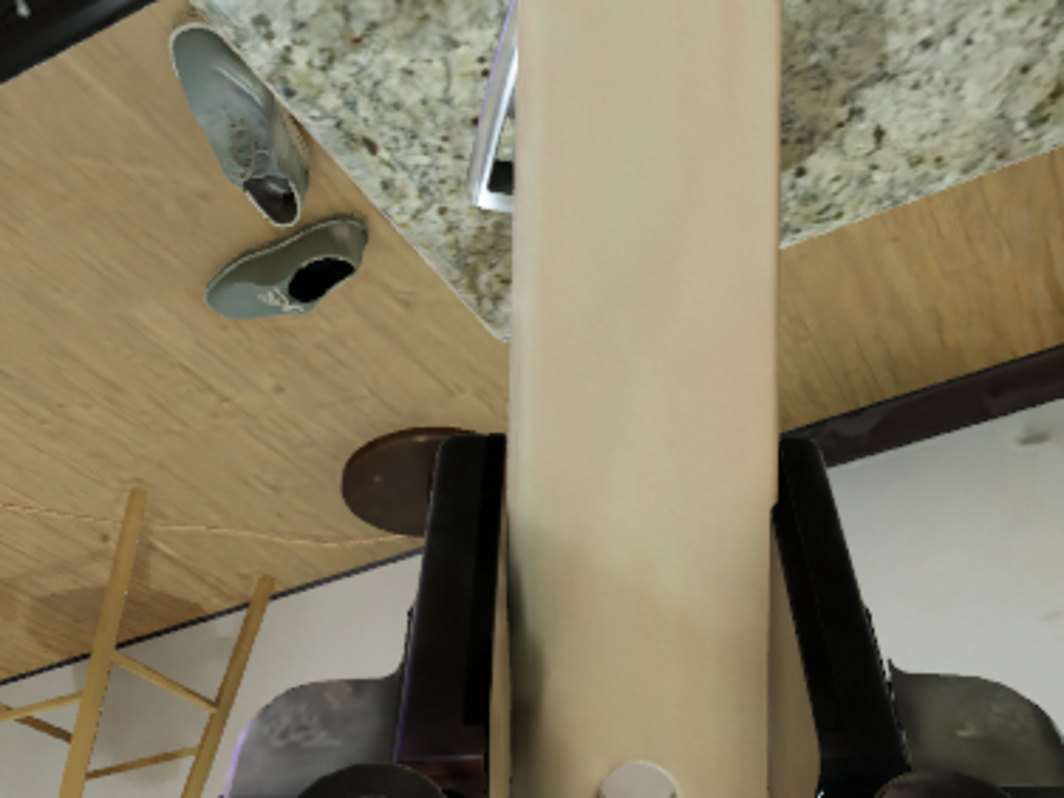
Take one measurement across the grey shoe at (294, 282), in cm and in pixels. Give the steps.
True size ≈ 12.2 cm
Opposite edges: (275, 238), (306, 310)
Size in the image = sqrt((306 - 275)^2 + (310 - 238)^2) = 78 px
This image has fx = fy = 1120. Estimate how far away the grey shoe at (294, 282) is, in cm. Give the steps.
Depth = focal length * true size / size in the image = 1120 * 12.2 / 78 = 175.2 cm
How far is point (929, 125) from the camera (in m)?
0.498
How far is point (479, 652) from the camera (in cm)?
8.3
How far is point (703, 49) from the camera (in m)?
0.094
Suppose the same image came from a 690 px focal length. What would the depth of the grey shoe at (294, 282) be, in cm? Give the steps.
Depth = focal length * true size / size in the image = 690 * 12.2 / 78 = 107.9 cm
